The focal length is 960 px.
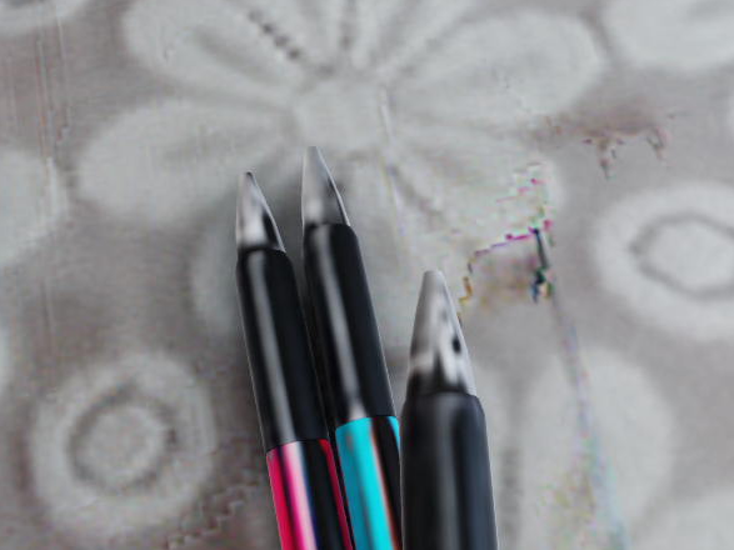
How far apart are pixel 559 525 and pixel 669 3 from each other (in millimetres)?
102

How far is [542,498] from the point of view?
149 mm

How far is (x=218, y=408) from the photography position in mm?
159

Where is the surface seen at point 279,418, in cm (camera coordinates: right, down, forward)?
(-1.3, 2.2, 14.7)

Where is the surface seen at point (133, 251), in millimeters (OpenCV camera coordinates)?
(-40, -4, 171)

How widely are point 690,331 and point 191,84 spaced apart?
0.331ft

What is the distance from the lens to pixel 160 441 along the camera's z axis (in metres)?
0.158

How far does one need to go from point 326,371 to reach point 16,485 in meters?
0.053

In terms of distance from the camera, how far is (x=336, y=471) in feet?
0.502

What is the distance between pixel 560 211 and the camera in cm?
16.8

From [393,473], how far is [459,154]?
62 mm

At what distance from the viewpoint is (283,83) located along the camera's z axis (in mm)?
183

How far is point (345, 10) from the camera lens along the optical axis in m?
0.188

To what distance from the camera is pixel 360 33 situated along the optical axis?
18.6 cm

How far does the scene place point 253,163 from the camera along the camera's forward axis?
0.579 ft

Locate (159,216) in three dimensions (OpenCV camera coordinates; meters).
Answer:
(-0.036, -0.010, 0.174)
